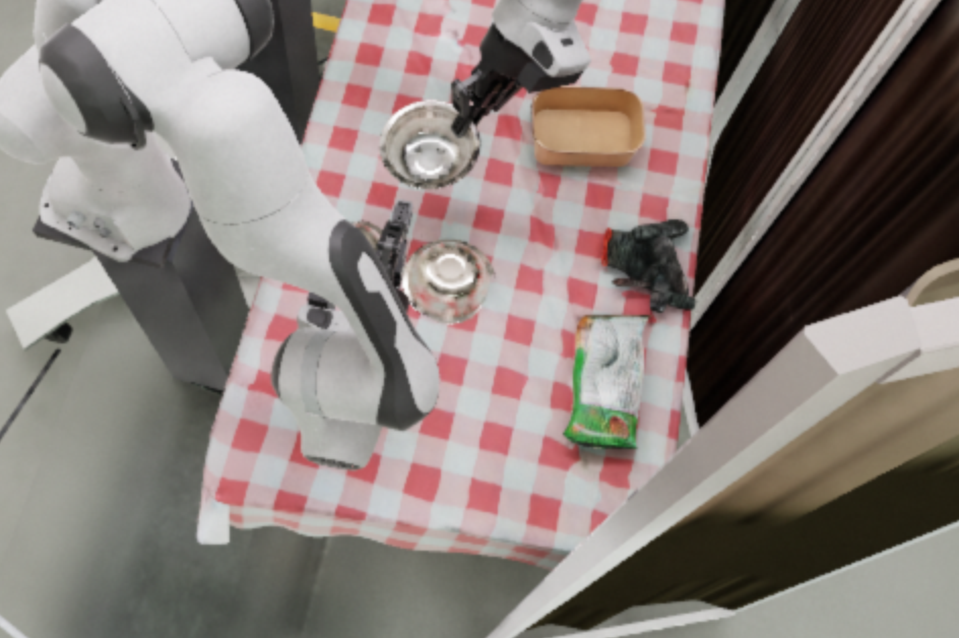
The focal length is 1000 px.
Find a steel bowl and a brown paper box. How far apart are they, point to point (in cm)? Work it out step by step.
Steel bowl: pixel (423, 153), depth ~ 136.0 cm
Brown paper box: pixel (594, 131), depth ~ 151.0 cm
Offset across the image ~ 27.6 cm
Depth offset = 151.0 - 136.0 = 15.0 cm
Total distance = sqrt(offset across the image**2 + depth offset**2) = sqrt(27.6**2 + 15.0**2) = 31.4 cm
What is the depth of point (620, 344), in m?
1.359
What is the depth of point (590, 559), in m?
0.694
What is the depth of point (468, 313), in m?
1.408
